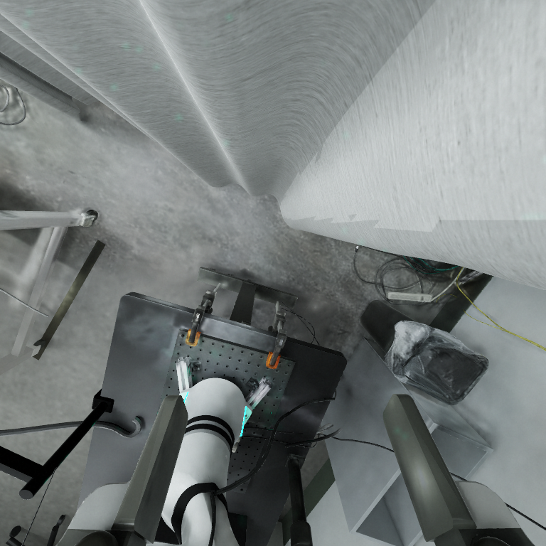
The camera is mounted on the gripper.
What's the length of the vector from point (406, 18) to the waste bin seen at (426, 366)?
1370 mm
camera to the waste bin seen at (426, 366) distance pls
1165 mm
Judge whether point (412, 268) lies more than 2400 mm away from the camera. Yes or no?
no
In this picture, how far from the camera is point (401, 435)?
89 mm
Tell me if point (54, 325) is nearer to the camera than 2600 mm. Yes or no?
yes
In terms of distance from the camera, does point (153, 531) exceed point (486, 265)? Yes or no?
no
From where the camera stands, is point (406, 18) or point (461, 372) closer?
point (406, 18)
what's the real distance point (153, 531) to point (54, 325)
1919 mm
